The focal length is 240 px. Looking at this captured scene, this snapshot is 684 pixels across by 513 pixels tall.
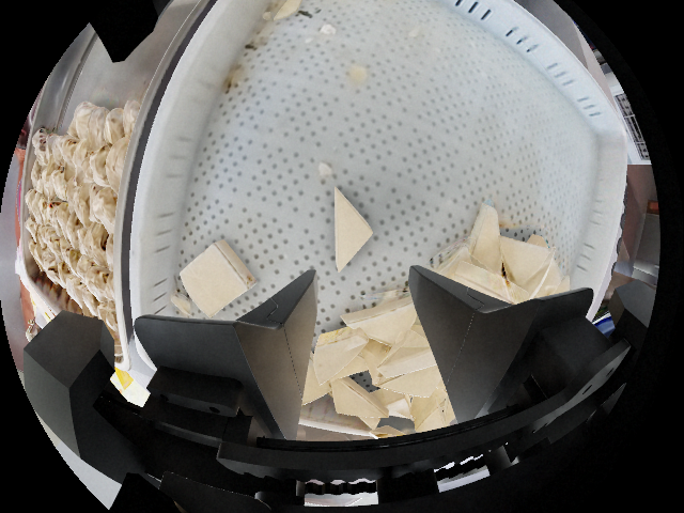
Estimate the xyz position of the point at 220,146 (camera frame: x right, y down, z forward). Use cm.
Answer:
(-10.0, -9.0, 16.4)

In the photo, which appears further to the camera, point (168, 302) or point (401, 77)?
point (168, 302)

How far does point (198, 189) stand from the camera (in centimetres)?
17.1

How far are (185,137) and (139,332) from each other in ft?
0.561

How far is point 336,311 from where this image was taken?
201 millimetres

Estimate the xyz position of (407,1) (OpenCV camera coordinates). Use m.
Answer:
(0.064, -0.250, 0.129)

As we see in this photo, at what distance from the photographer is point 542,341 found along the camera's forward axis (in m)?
0.037

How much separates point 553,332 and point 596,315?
154.4 centimetres

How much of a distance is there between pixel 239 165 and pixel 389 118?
125mm

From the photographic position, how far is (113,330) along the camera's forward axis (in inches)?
7.11

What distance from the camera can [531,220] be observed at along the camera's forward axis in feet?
0.611

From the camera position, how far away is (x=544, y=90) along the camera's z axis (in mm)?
149

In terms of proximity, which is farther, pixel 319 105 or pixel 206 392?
pixel 319 105

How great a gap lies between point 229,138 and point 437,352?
0.202 metres

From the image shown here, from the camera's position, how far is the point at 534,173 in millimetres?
174

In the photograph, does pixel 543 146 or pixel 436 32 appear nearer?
pixel 436 32

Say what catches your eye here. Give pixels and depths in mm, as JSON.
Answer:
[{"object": "square tofu block", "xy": [213, 283], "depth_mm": 175}]

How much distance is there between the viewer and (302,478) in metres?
0.026
